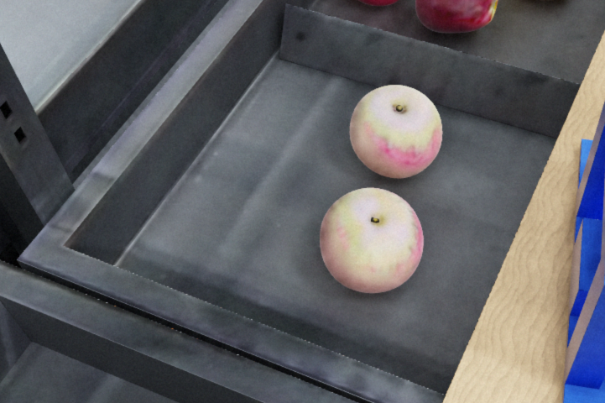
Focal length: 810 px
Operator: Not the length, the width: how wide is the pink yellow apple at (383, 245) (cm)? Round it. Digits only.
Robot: 8
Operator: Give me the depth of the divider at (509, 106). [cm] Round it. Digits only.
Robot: 77
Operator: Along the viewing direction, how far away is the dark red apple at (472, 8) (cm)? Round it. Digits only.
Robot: 80
